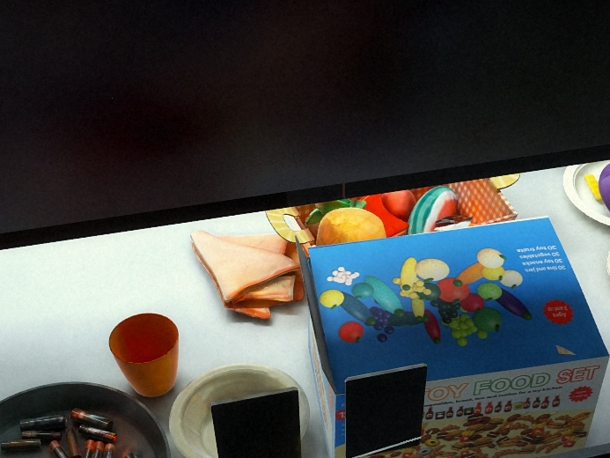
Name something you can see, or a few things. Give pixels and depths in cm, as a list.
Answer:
- peach cloth napkin (274, 276): 126.4 cm
- orange cup (150, 341): 118.2 cm

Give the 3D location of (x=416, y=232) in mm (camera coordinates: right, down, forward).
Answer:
(146, 4, 1285)

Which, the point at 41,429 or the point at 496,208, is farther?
the point at 496,208

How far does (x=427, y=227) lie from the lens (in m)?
1.29

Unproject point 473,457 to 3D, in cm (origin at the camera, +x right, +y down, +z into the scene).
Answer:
(18.4, 25.1, 107.1)

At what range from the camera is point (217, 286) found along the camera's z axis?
126.8 centimetres

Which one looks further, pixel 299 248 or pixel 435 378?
pixel 299 248

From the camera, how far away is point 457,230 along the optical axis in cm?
110.2

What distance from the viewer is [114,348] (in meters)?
1.14

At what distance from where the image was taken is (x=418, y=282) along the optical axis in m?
1.04

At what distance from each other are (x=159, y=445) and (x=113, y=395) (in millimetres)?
85

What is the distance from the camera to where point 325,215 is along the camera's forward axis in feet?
4.19

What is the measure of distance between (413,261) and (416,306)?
0.07 meters

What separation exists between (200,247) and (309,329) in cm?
22.4

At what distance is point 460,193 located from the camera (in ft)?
4.42

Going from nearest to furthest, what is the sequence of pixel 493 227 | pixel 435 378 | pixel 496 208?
1. pixel 435 378
2. pixel 493 227
3. pixel 496 208

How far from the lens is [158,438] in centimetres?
109.6

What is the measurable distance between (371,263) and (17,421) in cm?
44.6
